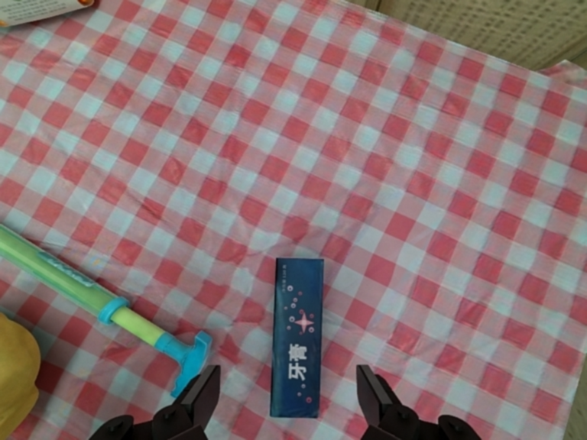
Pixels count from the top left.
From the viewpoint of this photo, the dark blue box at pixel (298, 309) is 23.5cm away.
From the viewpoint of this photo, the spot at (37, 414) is 26.0cm away.
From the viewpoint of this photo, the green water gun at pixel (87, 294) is 24.9cm away.
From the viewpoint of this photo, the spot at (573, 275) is 27.4cm away.
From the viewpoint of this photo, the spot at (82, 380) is 26.4cm away.
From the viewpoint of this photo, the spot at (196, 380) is 12.6cm away.
